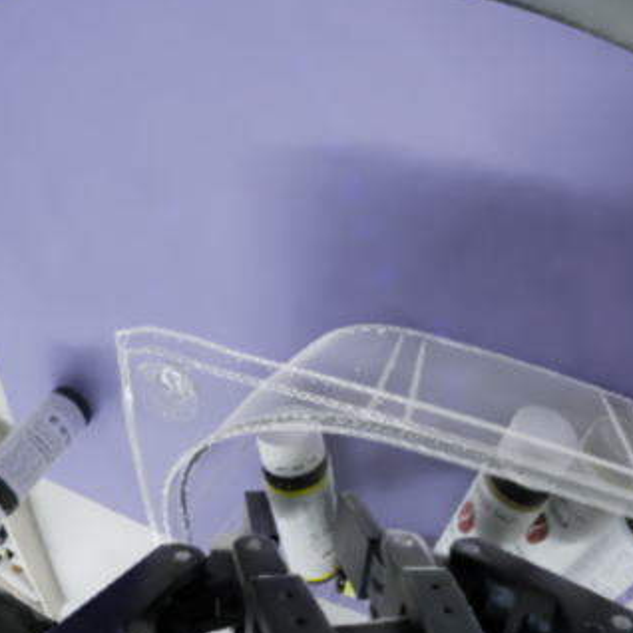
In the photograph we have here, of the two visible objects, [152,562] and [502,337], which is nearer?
[152,562]

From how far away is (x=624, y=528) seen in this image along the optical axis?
12.7cm

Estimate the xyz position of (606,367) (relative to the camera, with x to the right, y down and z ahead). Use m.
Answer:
(0.083, 0.010, 0.126)

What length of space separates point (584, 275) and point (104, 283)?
5.98 inches

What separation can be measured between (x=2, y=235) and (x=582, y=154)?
0.20 metres

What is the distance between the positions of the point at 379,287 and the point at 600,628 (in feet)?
0.34

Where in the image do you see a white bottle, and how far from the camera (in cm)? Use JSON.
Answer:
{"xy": [40, 446], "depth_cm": 17.6}

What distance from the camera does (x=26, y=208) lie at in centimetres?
15.9

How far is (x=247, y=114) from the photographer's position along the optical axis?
12.4 centimetres

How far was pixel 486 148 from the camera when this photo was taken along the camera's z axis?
0.11 metres

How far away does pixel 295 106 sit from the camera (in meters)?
0.12

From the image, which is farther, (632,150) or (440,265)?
(440,265)

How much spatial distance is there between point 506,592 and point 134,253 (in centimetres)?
15.2

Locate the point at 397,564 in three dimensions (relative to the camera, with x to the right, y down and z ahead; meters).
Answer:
(0.021, 0.058, 0.109)

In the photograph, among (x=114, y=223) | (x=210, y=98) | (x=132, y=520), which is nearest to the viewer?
(x=210, y=98)

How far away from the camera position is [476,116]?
108 mm

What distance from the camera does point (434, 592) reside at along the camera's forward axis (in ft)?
0.30

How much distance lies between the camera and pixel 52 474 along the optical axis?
255 mm
